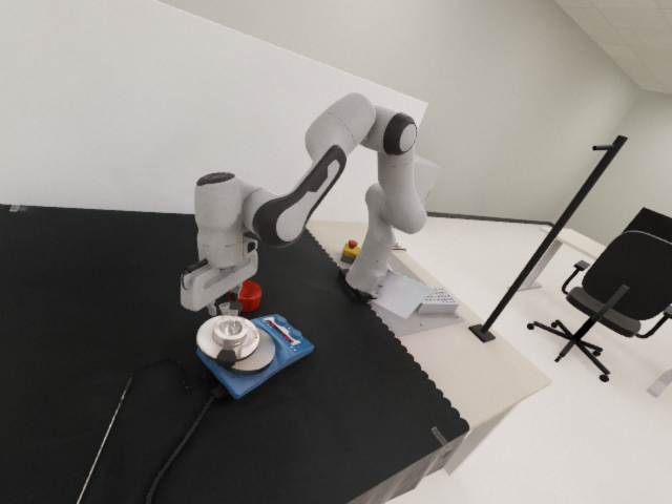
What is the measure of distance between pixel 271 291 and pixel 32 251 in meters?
0.70

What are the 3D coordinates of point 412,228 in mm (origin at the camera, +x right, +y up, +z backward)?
(245, 76, -1002)

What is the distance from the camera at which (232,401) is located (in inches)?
27.85

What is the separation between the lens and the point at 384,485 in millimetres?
683

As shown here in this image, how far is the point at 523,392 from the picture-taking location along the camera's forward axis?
3.387 feet

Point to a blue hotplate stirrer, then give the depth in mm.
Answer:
(253,371), 699 mm

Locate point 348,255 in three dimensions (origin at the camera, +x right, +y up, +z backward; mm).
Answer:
(54, -16, -1386)

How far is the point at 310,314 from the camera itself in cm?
104.0

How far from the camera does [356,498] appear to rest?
2.042 feet

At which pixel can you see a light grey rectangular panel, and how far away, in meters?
(406, 296), 1.182 meters

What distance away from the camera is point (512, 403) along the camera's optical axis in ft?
3.19

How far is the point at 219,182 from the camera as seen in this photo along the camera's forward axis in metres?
0.57

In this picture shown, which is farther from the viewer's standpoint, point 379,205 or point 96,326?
point 379,205

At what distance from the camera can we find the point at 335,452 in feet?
2.23

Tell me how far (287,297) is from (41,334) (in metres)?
0.62

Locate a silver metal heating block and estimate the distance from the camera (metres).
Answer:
[225,354], 0.668 metres

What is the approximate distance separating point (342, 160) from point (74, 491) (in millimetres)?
746

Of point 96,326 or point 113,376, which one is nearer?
point 113,376

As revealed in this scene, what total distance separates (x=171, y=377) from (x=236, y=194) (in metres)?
0.45

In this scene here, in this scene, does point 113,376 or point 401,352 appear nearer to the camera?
point 113,376
